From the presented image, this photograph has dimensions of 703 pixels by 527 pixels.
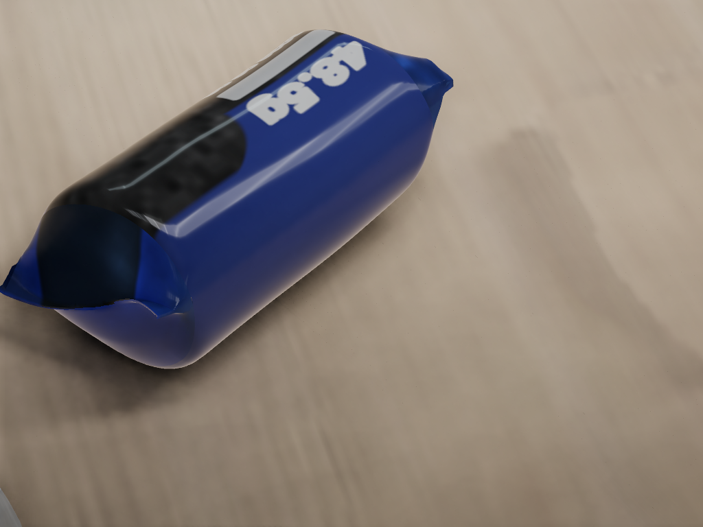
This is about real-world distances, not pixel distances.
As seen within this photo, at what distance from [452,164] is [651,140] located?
0.183ft

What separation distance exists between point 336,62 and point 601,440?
104mm

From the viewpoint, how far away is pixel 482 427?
14.92 inches

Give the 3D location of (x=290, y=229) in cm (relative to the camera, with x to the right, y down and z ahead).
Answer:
(-1.3, -0.7, 36.8)

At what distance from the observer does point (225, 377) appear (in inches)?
14.98

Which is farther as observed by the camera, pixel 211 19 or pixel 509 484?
pixel 211 19

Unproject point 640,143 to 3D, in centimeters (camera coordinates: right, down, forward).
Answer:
(7.6, -3.2, 44.9)

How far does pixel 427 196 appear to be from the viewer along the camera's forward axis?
1.398 ft

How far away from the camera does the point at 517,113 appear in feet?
1.48

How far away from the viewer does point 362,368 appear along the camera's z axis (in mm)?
387

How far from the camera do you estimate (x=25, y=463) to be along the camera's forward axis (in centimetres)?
35.9

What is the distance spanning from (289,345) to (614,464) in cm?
7.8

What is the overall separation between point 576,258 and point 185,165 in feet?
0.36

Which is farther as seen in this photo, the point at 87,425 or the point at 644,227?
the point at 644,227

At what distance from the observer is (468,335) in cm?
39.7

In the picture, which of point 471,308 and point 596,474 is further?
point 471,308

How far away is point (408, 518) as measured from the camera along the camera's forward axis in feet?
1.18

